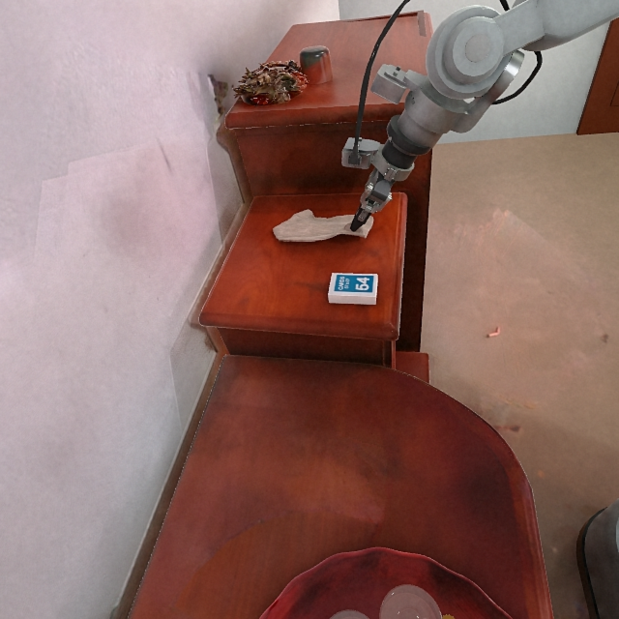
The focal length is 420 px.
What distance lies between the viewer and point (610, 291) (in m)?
1.680

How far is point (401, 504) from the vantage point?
0.604m

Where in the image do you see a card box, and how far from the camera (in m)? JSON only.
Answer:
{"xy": [363, 290], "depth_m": 0.683}

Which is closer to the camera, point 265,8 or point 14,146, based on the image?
point 14,146

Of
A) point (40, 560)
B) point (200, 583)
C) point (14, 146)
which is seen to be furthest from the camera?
point (200, 583)

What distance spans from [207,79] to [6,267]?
2.001ft

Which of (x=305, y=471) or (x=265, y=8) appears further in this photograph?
(x=265, y=8)

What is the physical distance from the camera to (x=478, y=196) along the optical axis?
7.378ft

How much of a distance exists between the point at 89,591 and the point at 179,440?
264 mm

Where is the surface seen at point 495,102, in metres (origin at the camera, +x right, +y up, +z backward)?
(0.257, 0.286, -0.578)

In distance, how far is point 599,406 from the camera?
1.370m

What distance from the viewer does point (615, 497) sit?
3.889 feet

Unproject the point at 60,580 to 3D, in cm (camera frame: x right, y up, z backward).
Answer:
(-31.4, -34.2, -52.9)

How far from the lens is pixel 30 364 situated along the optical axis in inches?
18.88

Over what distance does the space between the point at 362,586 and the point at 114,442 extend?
39.8 cm

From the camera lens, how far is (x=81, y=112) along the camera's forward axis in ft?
1.785

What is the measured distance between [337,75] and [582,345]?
1.293m

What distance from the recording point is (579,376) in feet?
4.764
